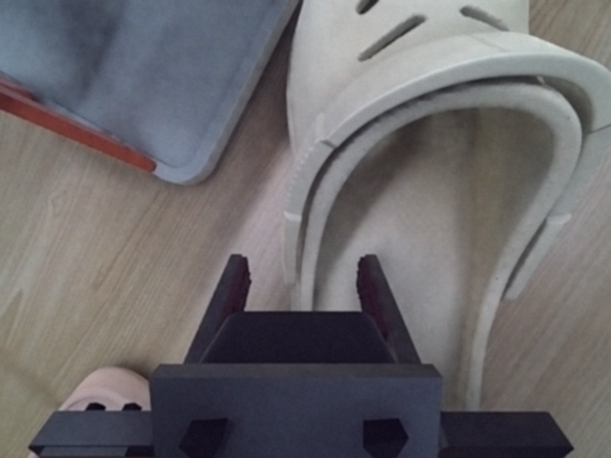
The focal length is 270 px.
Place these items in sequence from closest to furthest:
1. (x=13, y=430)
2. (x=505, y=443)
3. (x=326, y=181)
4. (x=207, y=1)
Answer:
(x=505, y=443)
(x=326, y=181)
(x=207, y=1)
(x=13, y=430)

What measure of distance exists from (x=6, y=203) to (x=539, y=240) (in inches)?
12.97

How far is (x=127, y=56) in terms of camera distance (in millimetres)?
179

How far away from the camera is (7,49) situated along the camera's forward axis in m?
0.193

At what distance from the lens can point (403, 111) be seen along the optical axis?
0.067 m

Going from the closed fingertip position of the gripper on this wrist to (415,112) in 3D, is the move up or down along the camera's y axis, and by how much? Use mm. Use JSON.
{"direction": "up", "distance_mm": 48}

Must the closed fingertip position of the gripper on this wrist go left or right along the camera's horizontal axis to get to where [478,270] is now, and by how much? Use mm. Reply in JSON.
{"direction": "right", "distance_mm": 69}

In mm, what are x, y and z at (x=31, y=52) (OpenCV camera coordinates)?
(-195, -125, 190)

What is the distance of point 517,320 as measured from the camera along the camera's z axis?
0.153 meters

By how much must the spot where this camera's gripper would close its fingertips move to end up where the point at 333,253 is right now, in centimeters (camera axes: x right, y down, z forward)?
(1.5, -0.7, 1.3)

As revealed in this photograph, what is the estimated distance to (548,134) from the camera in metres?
0.068

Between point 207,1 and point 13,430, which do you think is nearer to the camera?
point 207,1

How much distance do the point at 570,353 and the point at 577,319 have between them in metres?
0.020

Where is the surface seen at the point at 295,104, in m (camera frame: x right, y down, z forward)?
(-0.005, -0.058, 0.124)

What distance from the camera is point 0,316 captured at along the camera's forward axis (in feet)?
0.679

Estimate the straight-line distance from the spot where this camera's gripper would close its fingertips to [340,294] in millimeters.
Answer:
26

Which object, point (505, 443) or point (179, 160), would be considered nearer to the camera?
point (505, 443)

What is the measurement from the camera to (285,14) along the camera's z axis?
0.165 m

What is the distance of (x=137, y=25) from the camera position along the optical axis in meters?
0.177

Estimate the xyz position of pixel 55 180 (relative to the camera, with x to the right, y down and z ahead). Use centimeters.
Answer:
(-18.7, -3.6, 20.0)

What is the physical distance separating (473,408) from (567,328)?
9.3 cm

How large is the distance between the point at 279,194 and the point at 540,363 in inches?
7.14

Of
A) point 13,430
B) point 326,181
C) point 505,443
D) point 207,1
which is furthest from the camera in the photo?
point 13,430

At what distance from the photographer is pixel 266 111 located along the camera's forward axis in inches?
6.92

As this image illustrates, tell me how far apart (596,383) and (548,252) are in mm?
75

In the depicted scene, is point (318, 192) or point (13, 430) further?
point (13, 430)

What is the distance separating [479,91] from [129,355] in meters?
0.243
